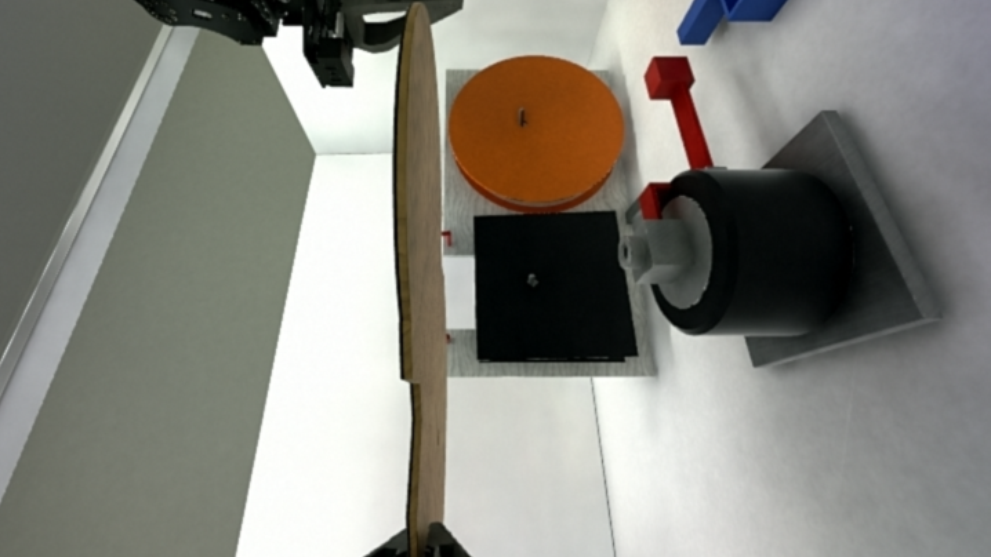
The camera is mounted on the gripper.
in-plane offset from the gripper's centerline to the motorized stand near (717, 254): 13 cm to the right, then 9 cm up
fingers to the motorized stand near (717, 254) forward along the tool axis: 5 cm
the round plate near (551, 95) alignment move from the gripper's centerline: 11 cm to the right, then 26 cm up
